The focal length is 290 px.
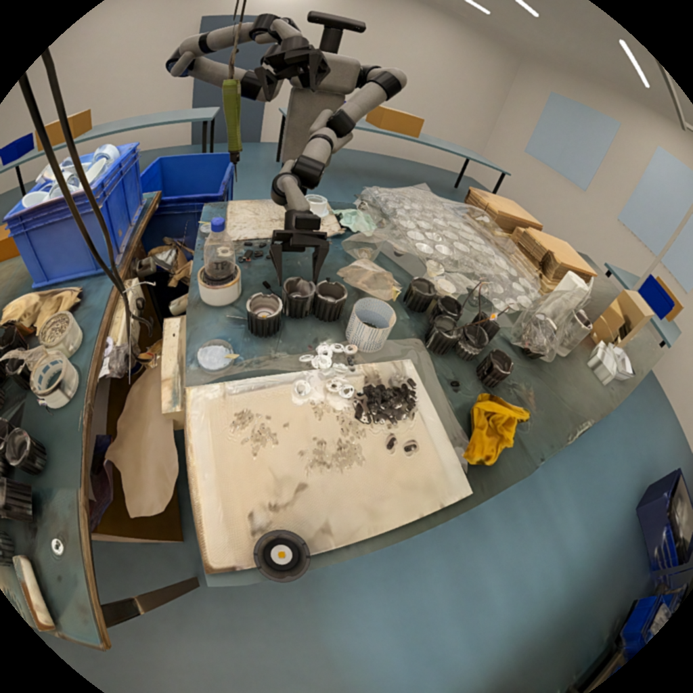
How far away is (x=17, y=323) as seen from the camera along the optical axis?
1.040 feet

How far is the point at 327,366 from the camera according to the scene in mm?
460

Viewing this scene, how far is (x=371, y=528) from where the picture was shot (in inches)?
12.93

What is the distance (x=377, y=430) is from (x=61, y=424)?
1.741 ft

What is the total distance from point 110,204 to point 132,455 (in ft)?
1.823

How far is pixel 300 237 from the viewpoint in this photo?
502mm

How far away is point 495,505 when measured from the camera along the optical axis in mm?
1082

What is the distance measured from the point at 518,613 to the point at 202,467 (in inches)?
57.61

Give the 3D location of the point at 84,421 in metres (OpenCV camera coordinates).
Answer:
(-0.424, 0.121, 0.325)

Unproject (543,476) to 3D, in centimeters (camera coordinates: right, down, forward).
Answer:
(105.9, 70.2, 121.1)

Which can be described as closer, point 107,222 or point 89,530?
point 89,530

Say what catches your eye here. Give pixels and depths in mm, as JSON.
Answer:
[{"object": "yellow cloth", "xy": [504, 417], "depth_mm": 434}, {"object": "carton", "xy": [613, 328], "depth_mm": 719}, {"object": "black finned heatsink", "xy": [304, 292], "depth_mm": 551}]

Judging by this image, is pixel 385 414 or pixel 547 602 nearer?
pixel 385 414

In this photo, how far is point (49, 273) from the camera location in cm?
43.1

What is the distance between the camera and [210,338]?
0.471 metres

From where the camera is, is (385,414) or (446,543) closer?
(385,414)

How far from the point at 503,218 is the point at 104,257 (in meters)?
1.244

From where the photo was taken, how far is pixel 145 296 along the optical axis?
81.7 centimetres
